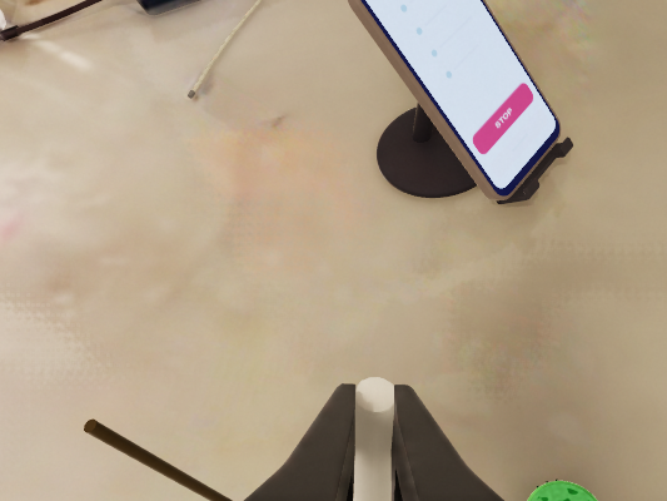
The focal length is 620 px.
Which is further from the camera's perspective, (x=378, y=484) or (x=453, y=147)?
(x=453, y=147)

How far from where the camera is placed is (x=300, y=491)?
7.1 cm

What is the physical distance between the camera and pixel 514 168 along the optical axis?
0.403 meters

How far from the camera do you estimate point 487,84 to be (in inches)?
15.38

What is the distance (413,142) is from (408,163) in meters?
0.022

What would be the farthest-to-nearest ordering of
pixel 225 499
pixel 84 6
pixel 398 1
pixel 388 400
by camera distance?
1. pixel 84 6
2. pixel 398 1
3. pixel 225 499
4. pixel 388 400

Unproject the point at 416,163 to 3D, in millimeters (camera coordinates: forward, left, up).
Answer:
(465, -63, 66)

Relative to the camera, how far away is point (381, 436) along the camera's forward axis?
11.0 centimetres

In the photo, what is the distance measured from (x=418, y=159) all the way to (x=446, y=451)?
39.9 centimetres

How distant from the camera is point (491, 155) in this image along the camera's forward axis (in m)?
0.394

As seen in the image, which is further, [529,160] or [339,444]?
[529,160]

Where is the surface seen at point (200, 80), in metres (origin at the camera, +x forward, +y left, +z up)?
(0.593, 0.126, 0.162)

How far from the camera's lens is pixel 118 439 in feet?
0.541

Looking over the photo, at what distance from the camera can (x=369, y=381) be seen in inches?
4.33

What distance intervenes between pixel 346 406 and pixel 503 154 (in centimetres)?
33.1

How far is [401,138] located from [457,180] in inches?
2.54

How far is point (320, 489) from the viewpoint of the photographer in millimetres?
72
